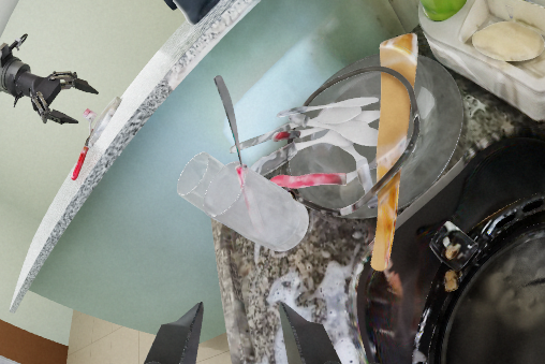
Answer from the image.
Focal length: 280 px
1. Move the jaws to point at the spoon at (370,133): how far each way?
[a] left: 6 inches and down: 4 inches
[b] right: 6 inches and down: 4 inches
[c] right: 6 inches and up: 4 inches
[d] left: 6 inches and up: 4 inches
[c] right: 6 inches and up: 4 inches
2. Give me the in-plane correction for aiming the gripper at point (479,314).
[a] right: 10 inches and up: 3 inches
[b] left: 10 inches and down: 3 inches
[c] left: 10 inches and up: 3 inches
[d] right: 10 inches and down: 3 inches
[d] right: 10 inches and down: 3 inches
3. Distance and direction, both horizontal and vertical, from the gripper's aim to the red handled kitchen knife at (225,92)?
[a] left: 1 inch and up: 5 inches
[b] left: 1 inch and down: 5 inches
[a] left: 1 inch and up: 5 inches
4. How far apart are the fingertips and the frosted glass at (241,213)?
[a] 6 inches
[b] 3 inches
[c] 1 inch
[a] 6 inches
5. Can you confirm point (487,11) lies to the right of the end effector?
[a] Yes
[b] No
[a] Yes
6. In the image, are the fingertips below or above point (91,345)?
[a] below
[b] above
[b] above
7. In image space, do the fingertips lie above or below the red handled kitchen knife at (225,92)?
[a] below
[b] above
[a] below
